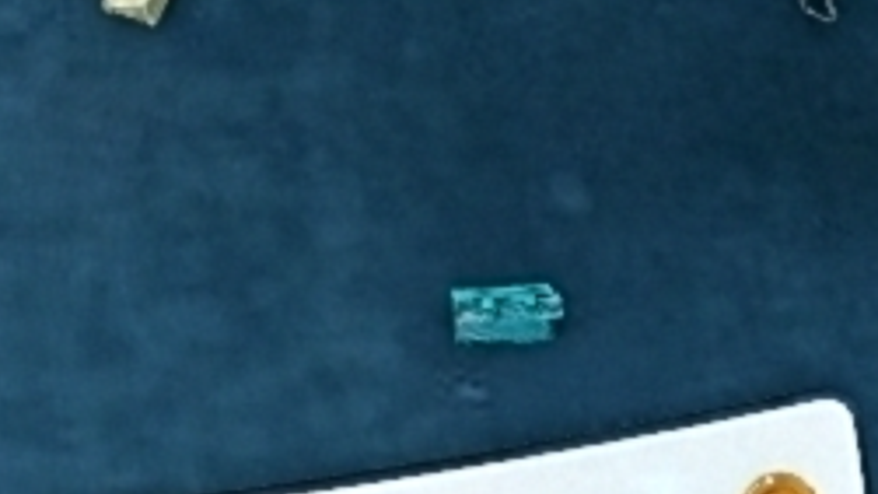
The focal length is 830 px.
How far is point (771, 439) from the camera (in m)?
0.263
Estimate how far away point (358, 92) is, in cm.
26.3
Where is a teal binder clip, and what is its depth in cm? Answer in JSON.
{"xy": [473, 317], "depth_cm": 24.2}
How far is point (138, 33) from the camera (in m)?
0.254
